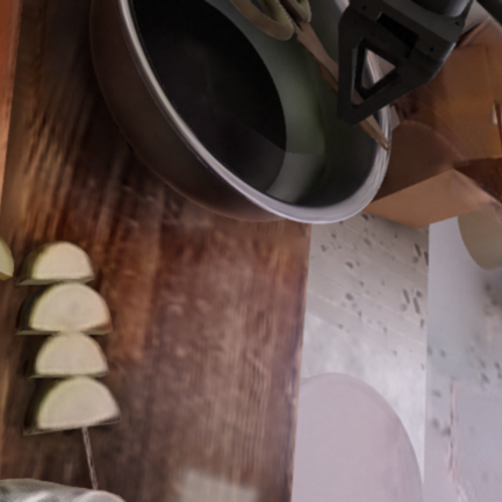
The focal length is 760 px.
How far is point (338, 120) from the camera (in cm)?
66.4
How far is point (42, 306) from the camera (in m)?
0.438
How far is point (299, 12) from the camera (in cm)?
51.1
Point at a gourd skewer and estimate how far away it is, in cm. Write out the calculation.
Pixel: (57, 306)
Edges: (28, 369), (106, 362)
Span in the image = √((106 - 28)² + (369 - 362)²) = 78 px
Physical span ≈ 4.6 cm
Distance from the camera = focal length · physical span / span in the image = 760 · 4.6 / 78 = 44.8 cm
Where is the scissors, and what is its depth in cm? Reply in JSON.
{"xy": [282, 23], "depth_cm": 49.1}
